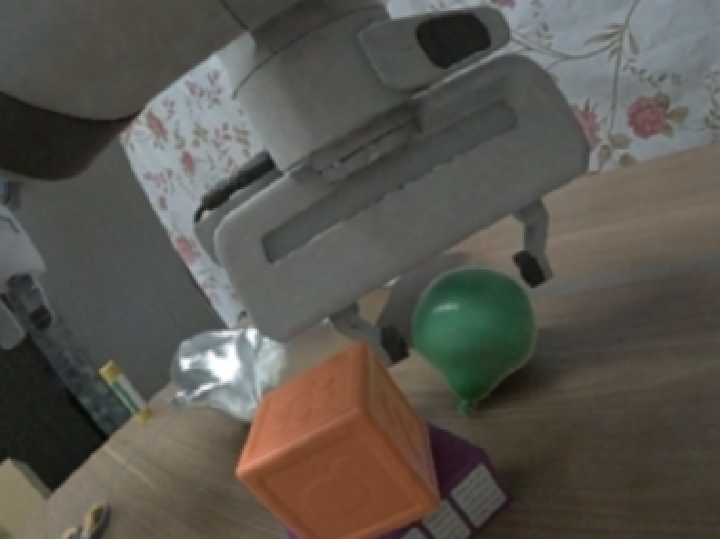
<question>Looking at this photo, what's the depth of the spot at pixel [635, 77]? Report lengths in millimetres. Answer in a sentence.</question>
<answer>The image puts the spot at pixel [635, 77] at a depth of 455 millimeters.</answer>
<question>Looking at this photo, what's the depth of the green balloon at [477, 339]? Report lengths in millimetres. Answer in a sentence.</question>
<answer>The image puts the green balloon at [477, 339] at a depth of 237 millimeters.</answer>
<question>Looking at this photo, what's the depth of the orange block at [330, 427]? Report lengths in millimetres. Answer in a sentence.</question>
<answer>The image puts the orange block at [330, 427] at a depth of 150 millimeters.</answer>
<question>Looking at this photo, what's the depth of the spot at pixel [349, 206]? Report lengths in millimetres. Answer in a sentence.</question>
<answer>The image puts the spot at pixel [349, 206] at a depth of 240 millimeters.</answer>
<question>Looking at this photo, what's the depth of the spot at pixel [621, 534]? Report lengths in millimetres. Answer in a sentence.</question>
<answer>The image puts the spot at pixel [621, 534] at a depth of 138 millimeters.</answer>
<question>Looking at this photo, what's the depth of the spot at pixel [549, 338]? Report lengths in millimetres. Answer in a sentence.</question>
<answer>The image puts the spot at pixel [549, 338] at a depth of 282 millimeters.</answer>
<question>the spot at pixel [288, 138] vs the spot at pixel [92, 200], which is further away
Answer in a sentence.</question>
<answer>When the spot at pixel [288, 138] and the spot at pixel [92, 200] are compared by camera distance, the farther is the spot at pixel [92, 200].</answer>
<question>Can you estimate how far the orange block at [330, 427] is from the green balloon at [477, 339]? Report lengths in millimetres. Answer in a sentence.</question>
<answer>The distance of the green balloon at [477, 339] from the orange block at [330, 427] is about 111 millimeters.</answer>
